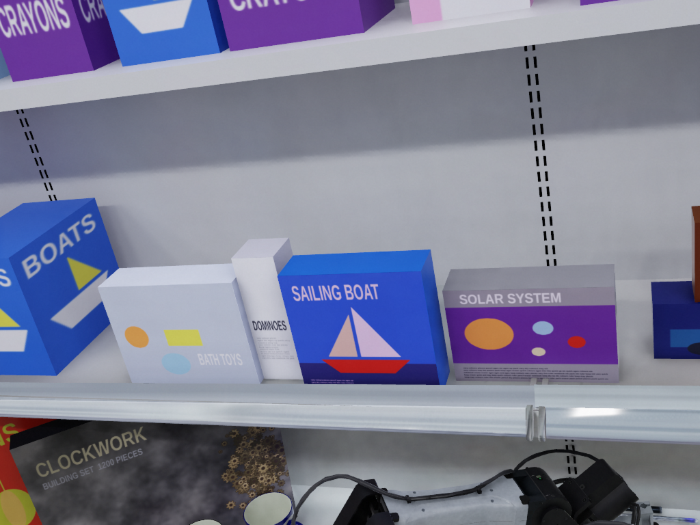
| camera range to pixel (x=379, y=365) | 42.0 inches. |
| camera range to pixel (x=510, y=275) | 40.7 inches. |
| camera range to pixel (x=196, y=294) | 44.3 inches. |
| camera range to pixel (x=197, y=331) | 45.5 inches. |
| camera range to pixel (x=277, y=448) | 59.5 inches. |
